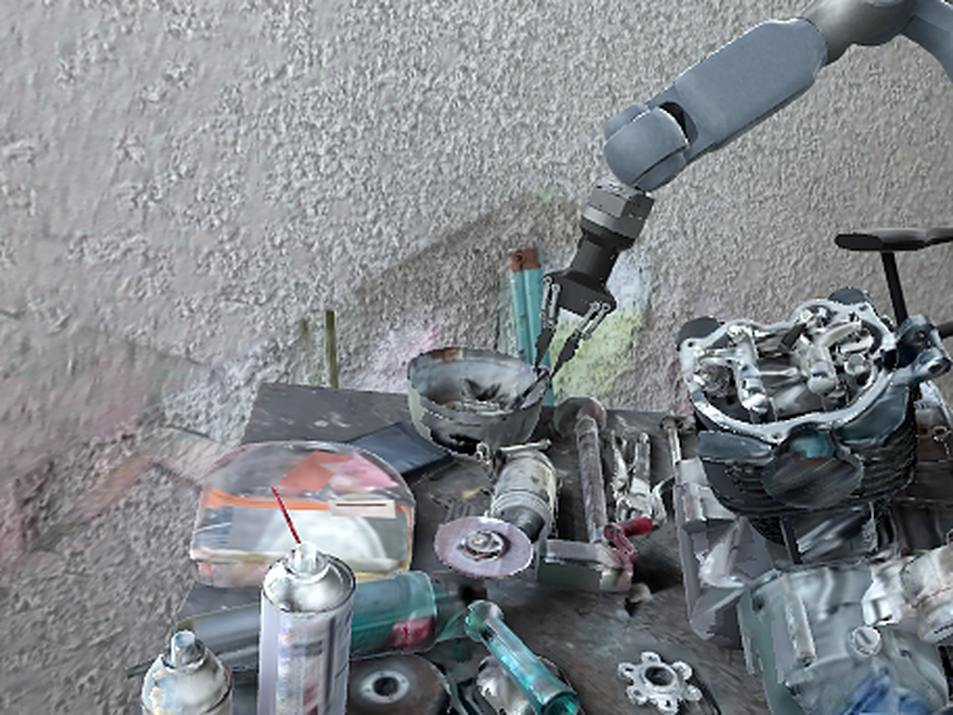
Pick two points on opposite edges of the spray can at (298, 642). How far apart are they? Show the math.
Physical size ~ 6.2 cm
Edge pixels: (259, 641), (348, 644)
Size in the image = sqrt((348 - 259)**2 + (644 - 641)**2) = 89 px
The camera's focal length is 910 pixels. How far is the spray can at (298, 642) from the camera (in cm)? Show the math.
Distance from the camera = focal length * physical size / size in the image = 910 * 6.2 / 89 = 63.4 cm
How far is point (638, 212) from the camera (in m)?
1.05
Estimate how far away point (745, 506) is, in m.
0.70
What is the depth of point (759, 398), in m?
0.66
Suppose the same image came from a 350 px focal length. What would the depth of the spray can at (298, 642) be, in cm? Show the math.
Distance from the camera = focal length * physical size / size in the image = 350 * 6.2 / 89 = 24.4 cm
